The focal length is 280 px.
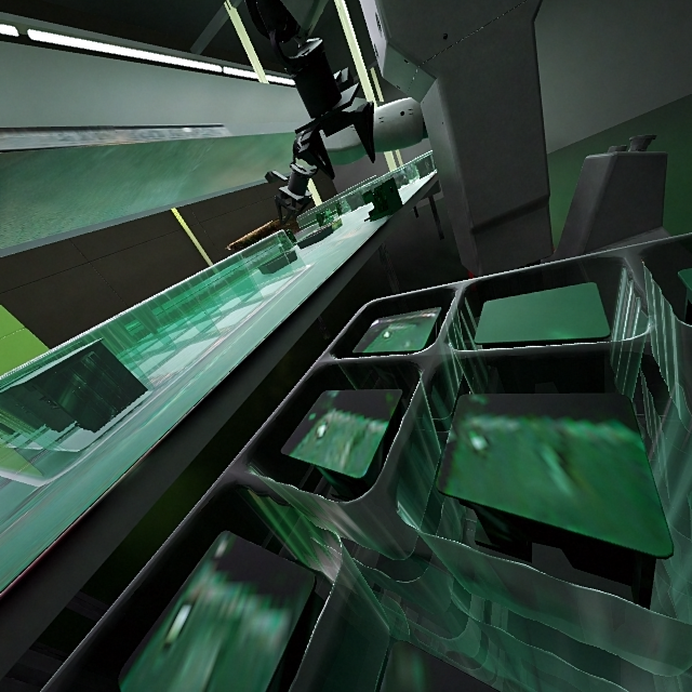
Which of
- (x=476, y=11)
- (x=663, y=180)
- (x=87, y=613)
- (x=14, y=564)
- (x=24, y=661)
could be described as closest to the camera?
(x=14, y=564)

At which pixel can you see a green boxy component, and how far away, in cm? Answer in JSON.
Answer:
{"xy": [381, 196], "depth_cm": 55.4}

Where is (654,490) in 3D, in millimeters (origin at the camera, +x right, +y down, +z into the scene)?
(85, 40, 77)

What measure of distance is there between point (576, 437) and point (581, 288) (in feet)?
0.356

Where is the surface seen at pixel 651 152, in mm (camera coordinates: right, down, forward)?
(592, -374, 545)

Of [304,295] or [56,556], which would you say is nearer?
[56,556]

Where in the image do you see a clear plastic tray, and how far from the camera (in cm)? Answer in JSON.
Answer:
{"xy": [115, 387], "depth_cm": 21.1}

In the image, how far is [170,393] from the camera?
0.763 feet

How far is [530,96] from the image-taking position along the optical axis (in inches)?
18.88

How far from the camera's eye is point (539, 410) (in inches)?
4.38

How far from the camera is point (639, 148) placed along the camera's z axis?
0.567m

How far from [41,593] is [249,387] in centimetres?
13.7

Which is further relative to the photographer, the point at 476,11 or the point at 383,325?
the point at 476,11

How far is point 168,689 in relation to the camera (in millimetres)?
87

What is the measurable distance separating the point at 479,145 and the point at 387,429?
60.0cm

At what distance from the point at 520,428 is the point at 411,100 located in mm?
898

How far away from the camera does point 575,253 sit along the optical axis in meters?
0.652

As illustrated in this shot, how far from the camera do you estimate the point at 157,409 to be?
21.4 cm

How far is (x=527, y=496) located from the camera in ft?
0.291
